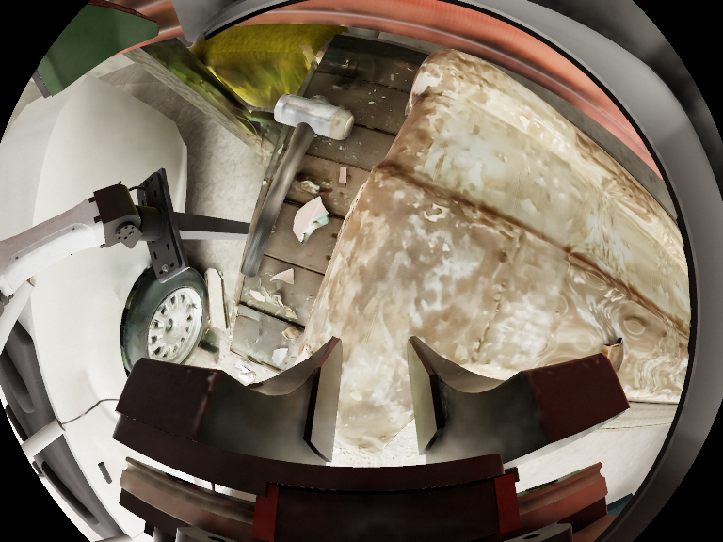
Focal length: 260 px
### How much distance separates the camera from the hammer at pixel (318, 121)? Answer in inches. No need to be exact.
About 13in from the camera.

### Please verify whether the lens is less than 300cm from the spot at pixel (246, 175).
yes

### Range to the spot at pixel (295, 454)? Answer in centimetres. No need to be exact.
I'd say 6cm.

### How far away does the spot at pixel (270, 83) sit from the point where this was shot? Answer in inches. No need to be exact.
The camera is 22in from the spot at pixel (270, 83).

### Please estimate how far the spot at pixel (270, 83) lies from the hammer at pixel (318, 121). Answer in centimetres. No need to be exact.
Roughly 42cm in a straight line.

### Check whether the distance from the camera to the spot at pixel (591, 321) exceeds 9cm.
yes

